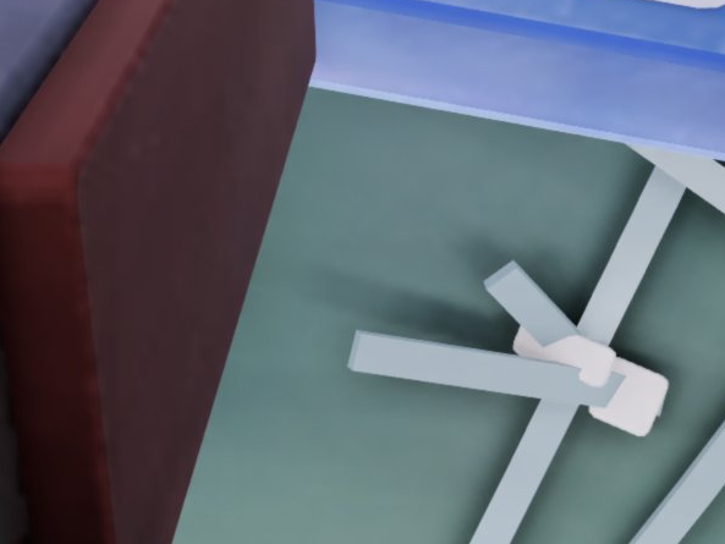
From the camera's viewpoint, the closer of pixel x=518, y=208 and pixel x=206, y=384 is pixel x=206, y=384.
The estimated depth of pixel x=218, y=196 from the camera is 3.4 in.
The camera is separated from pixel x=303, y=415 by 9.4 in.
The distance separating pixel x=303, y=415 and pixel x=518, y=208 is roughly 1.6 in.
As for pixel x=432, y=105 and pixel x=560, y=467, the farther away is pixel x=560, y=467.
The distance from the camera to pixel x=575, y=267 comes out to 9.1 in.
